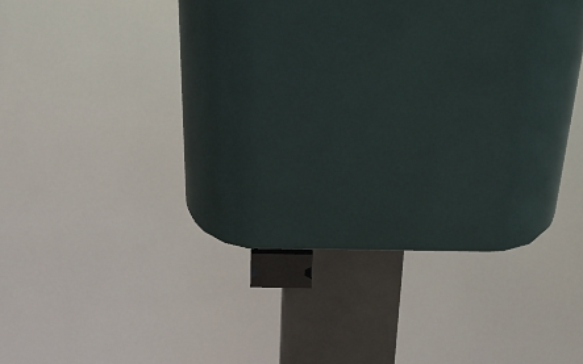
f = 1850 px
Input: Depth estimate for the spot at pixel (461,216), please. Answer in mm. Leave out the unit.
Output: 205
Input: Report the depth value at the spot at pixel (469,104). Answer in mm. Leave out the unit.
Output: 196
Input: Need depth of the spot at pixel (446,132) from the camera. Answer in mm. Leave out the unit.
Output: 198
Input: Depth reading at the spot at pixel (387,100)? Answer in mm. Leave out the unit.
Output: 195
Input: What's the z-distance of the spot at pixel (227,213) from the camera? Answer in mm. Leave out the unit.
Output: 206
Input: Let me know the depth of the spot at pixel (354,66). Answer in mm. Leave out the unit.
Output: 193
